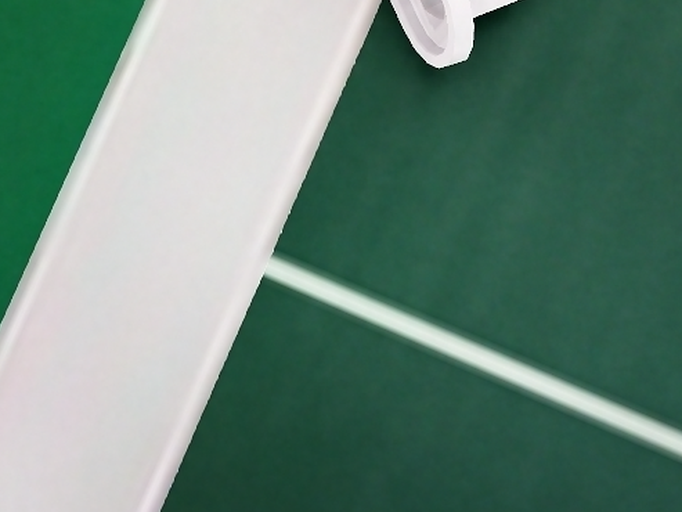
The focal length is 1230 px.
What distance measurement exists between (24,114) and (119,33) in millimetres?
24

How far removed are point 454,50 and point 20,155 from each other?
3.45 inches

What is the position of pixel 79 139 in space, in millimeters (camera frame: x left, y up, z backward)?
(51, 23, -243)

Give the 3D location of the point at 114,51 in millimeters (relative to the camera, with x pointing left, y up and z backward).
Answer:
(44, 40, -244)

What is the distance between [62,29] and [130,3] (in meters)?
0.014

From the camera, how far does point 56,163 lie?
0.243 metres

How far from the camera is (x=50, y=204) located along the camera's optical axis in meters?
0.242

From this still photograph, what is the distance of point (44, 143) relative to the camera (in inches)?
9.57

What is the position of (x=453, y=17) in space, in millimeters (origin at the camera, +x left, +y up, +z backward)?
(-20, 42, -216)

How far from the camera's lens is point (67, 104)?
0.799 feet

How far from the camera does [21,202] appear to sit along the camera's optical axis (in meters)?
0.243

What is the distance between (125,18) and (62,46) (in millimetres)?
13

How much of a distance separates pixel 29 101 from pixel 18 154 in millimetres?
11

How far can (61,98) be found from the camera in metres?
0.244

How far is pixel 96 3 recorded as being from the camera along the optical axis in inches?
9.63

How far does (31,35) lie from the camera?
9.63 inches

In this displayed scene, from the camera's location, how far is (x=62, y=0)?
245mm

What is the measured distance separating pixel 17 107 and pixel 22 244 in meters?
0.027
